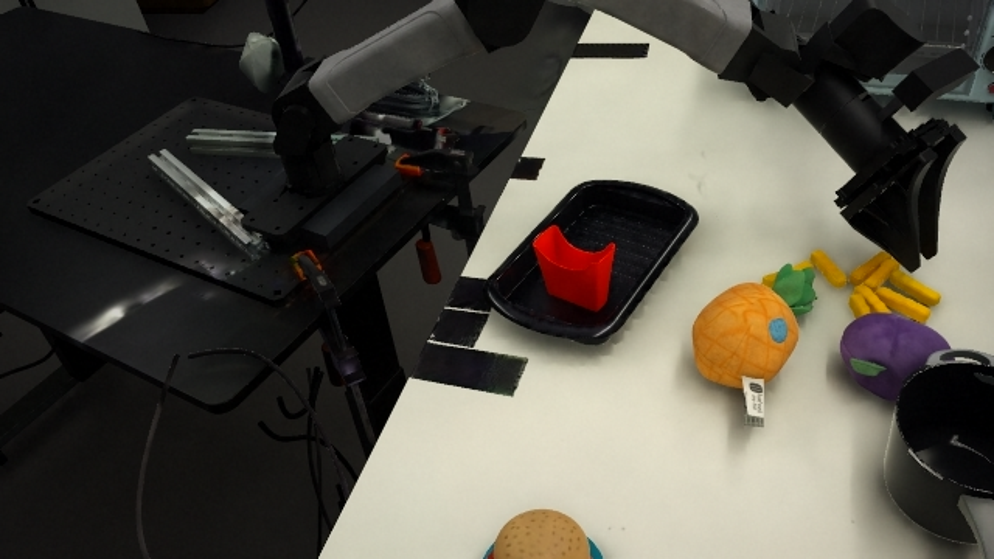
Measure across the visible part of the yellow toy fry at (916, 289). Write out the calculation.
True size ≈ 5.1 cm
Opposite edges: (890, 274), (938, 302)
Size in the image = √((938 − 890)² + (302 − 274)²) = 56 px
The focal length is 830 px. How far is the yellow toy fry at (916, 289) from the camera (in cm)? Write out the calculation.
Depth = focal length × true size / size in the image = 830 × 5.1 / 56 = 75.6 cm
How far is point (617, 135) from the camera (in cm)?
108.9
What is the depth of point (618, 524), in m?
0.66
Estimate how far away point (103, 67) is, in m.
1.42
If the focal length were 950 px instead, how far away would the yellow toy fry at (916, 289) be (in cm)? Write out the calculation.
Depth = focal length × true size / size in the image = 950 × 5.1 / 56 = 86.5 cm
